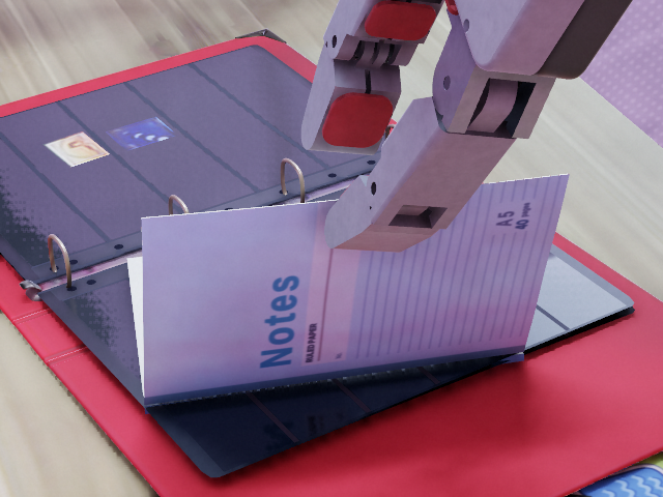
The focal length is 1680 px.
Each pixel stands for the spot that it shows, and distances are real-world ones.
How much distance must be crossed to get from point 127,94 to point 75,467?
401 millimetres

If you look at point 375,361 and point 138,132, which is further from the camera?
point 138,132

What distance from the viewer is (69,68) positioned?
4.096ft

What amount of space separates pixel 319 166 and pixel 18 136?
8.39 inches

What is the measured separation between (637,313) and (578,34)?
0.361 meters

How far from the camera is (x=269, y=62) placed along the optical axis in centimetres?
124.0

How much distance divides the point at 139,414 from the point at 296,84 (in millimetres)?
387

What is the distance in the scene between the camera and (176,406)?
884 mm

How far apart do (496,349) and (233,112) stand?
343 millimetres

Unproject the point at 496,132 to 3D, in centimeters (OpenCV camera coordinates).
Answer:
(6.7, -4.7, 68.5)

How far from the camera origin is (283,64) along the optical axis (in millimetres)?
1237

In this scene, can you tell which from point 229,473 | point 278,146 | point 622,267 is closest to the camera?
point 229,473

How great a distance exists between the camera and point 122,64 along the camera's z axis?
1.253 meters

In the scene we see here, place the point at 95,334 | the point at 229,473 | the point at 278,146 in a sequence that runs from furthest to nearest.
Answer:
the point at 278,146, the point at 95,334, the point at 229,473

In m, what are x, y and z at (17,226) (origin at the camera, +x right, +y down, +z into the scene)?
(-0.196, -0.014, 1.051)

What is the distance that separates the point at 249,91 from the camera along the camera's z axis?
3.944 feet

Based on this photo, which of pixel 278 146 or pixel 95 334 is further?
pixel 278 146

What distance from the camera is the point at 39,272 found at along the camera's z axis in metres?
1.003

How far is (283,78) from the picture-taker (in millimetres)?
1219

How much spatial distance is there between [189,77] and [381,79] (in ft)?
1.485

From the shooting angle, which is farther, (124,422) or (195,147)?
(195,147)

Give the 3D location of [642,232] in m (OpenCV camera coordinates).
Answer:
(0.194, -0.010, 1.049)

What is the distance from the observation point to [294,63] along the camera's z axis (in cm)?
124.3
